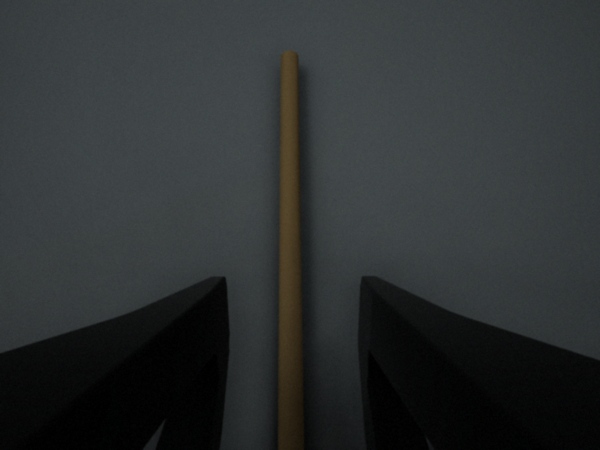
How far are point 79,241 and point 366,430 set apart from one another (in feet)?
0.255

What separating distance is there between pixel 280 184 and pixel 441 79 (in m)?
0.057

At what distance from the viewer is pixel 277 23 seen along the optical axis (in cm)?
17.6

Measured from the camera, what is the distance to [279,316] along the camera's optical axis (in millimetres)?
124

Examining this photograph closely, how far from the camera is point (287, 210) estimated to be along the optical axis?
136mm

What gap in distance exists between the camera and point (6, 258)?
5.32 inches

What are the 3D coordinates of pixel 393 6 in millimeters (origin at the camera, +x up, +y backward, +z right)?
(64, -180, 27)

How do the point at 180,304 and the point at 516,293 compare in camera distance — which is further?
the point at 516,293

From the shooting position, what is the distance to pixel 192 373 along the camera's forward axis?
77 millimetres

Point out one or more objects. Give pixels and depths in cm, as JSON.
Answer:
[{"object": "wooden stick", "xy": [292, 255], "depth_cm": 13.0}]

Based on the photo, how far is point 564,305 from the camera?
0.130m

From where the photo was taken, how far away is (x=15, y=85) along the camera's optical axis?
0.532 ft

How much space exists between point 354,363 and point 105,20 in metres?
0.120

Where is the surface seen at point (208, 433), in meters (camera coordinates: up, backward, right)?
(-0.030, -0.089, -0.013)

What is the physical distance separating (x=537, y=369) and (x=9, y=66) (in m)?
0.161

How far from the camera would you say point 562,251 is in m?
0.137

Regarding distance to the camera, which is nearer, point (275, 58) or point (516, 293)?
point (516, 293)

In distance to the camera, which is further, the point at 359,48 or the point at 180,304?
the point at 359,48
